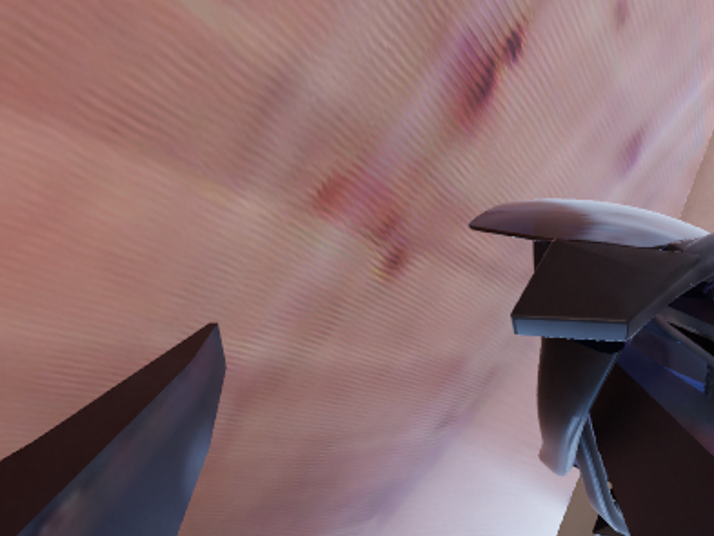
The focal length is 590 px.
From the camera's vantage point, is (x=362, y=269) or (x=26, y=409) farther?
(x=362, y=269)

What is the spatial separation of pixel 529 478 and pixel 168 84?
1.437 feet

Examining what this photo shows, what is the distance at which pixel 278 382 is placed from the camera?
0.21m

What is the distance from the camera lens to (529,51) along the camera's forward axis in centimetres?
26.4

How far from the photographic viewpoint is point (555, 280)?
0.08m

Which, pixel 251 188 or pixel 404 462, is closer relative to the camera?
pixel 251 188

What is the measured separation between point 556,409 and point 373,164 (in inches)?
5.32

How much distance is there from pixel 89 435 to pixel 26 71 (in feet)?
0.28

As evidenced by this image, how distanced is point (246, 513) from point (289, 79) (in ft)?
0.51

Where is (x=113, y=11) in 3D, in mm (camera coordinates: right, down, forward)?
(-53, -56, 135)

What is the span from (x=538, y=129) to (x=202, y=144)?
0.627 ft

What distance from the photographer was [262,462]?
221 millimetres

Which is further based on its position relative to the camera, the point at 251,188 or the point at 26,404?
the point at 251,188

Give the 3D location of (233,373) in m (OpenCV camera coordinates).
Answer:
(-0.040, 0.035, 0.196)

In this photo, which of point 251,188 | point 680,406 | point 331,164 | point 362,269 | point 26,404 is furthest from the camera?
point 362,269

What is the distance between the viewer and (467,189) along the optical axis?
0.865 ft

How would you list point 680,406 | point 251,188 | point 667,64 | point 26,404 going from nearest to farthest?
point 680,406, point 26,404, point 251,188, point 667,64

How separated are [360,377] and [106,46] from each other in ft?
0.52

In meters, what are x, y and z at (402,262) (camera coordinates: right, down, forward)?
(0.019, -0.002, 0.245)

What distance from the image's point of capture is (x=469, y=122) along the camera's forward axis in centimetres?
24.8

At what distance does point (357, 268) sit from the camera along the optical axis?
22.4 centimetres

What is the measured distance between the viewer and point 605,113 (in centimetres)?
34.9

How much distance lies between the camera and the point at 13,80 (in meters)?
0.13
